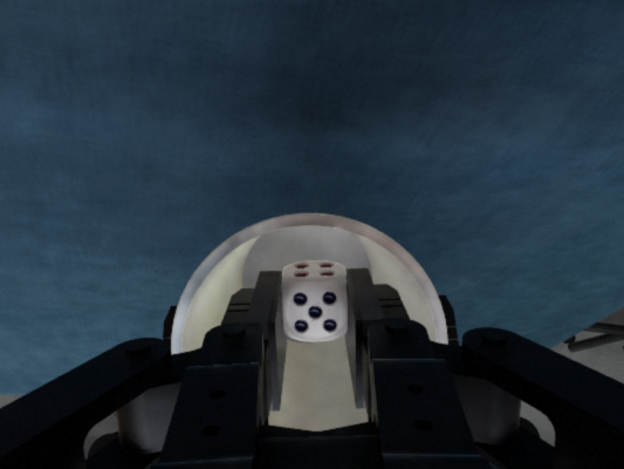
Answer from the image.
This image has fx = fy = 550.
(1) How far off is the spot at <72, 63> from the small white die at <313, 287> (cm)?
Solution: 11.9 centimetres
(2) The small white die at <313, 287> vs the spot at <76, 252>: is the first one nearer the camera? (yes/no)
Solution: yes
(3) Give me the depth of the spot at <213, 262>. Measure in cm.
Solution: 14.6 centimetres
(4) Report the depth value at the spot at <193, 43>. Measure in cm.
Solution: 18.4 centimetres
